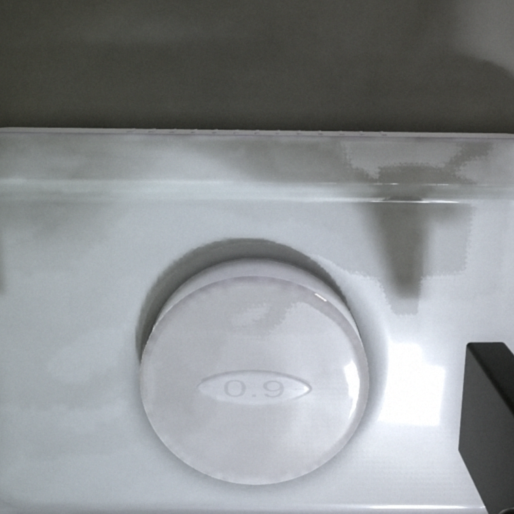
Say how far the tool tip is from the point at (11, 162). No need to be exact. 6 cm
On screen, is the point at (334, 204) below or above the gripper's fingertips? above
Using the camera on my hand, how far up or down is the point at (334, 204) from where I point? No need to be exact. 3 cm up
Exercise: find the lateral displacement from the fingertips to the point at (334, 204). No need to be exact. 2 cm right
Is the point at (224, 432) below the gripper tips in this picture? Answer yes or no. yes
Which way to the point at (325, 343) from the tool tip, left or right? right
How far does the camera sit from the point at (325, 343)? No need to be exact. 15 cm
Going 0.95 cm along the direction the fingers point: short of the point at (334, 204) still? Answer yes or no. yes
